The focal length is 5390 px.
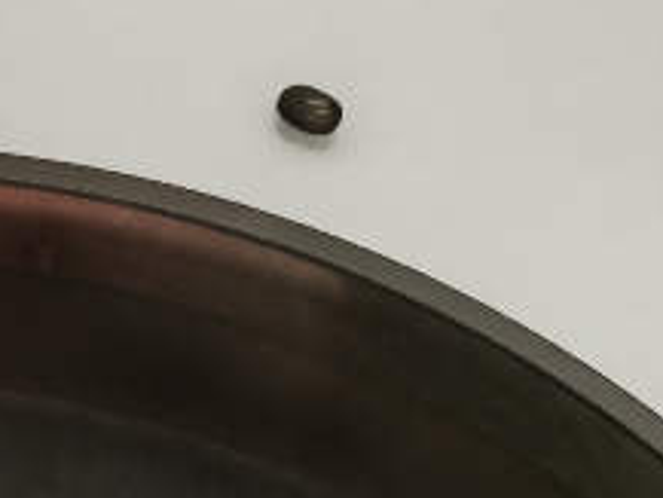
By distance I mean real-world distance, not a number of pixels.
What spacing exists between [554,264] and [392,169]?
1.20 inches

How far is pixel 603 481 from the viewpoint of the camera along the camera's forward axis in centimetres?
74.3

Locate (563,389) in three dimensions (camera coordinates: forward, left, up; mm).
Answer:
(739, -32, -19)

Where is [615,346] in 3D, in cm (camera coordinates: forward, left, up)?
(82.2, -4.3, -1.5)

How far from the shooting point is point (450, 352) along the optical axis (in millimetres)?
748

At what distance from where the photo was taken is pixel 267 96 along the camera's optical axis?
84.9 cm

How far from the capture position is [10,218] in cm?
75.8

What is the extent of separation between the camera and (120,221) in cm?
75.6

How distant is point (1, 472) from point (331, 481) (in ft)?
0.159

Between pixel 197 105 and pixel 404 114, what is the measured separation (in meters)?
0.033

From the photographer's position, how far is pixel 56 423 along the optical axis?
774mm

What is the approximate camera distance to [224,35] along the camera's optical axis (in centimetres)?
85.6

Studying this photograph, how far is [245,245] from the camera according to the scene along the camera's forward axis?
0.752 metres

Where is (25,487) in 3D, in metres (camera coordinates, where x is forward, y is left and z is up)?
(0.776, 0.044, -0.034)

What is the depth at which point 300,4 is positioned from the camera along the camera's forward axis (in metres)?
0.862
